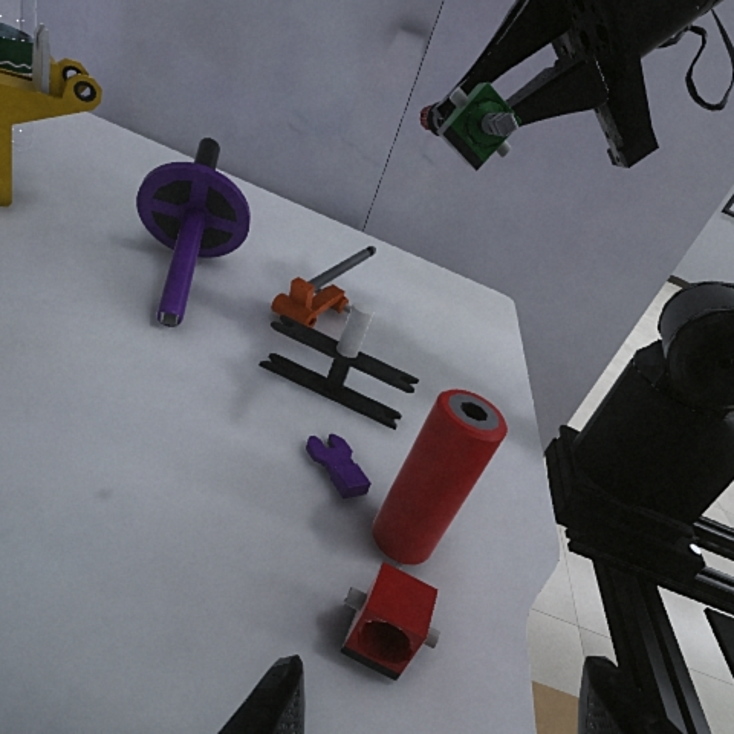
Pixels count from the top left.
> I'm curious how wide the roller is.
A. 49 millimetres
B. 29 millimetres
B
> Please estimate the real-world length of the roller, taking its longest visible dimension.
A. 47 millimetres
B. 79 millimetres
B
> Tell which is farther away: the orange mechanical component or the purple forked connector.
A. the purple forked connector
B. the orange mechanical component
B
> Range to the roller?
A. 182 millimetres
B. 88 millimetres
A
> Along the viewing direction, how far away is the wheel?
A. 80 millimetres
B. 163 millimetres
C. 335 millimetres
C
